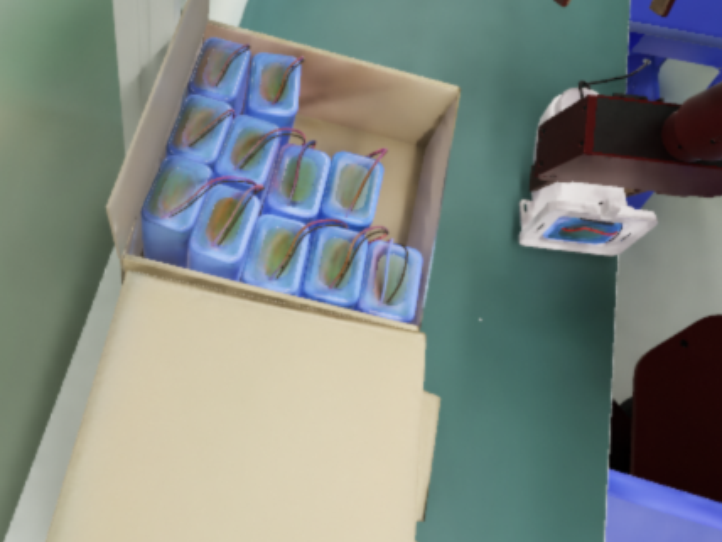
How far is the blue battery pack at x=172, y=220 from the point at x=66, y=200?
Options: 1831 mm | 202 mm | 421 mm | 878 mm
202 mm
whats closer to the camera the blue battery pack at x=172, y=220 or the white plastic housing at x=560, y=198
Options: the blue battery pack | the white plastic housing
the blue battery pack
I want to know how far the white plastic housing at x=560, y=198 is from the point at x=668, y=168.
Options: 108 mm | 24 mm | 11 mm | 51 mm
108 mm
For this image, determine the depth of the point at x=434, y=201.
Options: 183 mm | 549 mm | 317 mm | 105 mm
549 mm
